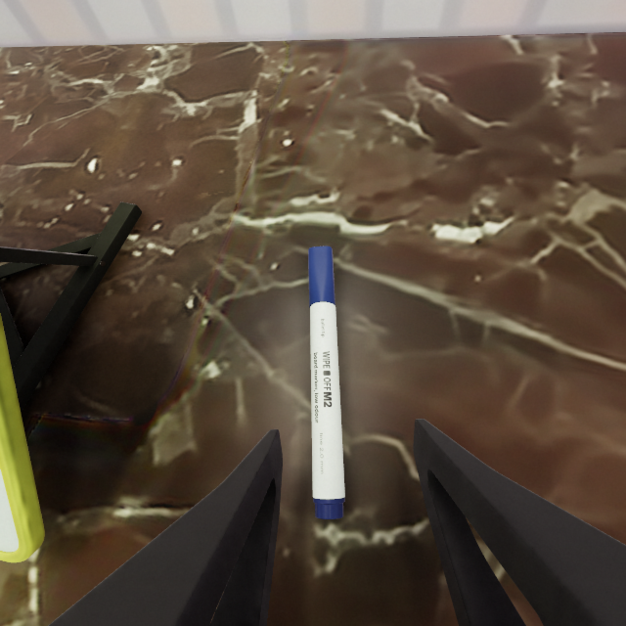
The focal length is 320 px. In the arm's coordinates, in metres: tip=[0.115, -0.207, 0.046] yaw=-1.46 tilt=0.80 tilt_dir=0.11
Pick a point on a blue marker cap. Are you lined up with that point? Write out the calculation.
Blue marker cap: at (320, 280)
Going straight down, the gripper lands at: (342, 443)
Offset right in the image ≈ -0.008 m
Offset up in the image ≈ 0.091 m
Image right, in the arm's axes = (cos(yaw), sin(yaw)) = (cos(-1.46), sin(-1.46)) = (0.111, -0.994)
Image up, in the arm's axes = (-sin(yaw), cos(yaw)) = (0.994, 0.111)
Move = offset right × image right + offset up × image up = -0.008 × (0.111, -0.994) + 0.091 × (0.994, 0.111) = (0.090, 0.018) m
Goal = tip + move = (0.115, -0.207) + (0.090, 0.018) = (0.205, -0.189) m
Distance to move = √(0.090² + 0.018²) = 0.092 m
Lined up (within 0.02 m)? 0.092 ≥ 0.02, so no
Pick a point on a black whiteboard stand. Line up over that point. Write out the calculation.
Black whiteboard stand: at (63, 314)
Going straight down, the gripper lands at: (342, 443)
Offset right in the image ≈ -0.173 m
Offset up in the image ≈ 0.081 m
Image right, in the arm's axes = (cos(yaw), sin(yaw)) = (cos(-1.46), sin(-1.46)) = (0.111, -0.994)
Image up, in the arm's axes = (-sin(yaw), cos(yaw)) = (0.994, 0.111)
Move = offset right × image right + offset up × image up = -0.173 × (0.111, -0.994) + 0.081 × (0.994, 0.111) = (0.061, 0.181) m
Goal = tip + move = (0.115, -0.207) + (0.061, 0.181) = (0.176, -0.026) m
Distance to move = √(0.061² + 0.181²) = 0.191 m
Lined up already (within 0.02 m)? 0.191 ≥ 0.02, so no
